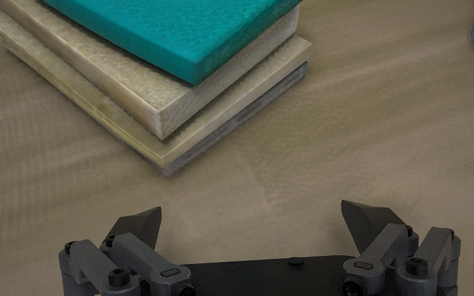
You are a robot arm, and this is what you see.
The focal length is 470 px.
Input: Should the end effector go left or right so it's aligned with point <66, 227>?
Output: Left.
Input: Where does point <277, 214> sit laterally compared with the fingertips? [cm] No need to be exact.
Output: 2 cm right.
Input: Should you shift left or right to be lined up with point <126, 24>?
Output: Left.
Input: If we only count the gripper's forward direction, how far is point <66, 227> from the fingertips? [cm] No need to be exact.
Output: Roughly 3 cm.
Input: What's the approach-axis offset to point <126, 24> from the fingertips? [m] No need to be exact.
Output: Roughly 0.04 m.
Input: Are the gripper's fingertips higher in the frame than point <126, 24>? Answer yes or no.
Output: No.
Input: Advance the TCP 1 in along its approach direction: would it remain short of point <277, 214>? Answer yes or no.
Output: Yes.
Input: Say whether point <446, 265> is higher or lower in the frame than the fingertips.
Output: Lower.
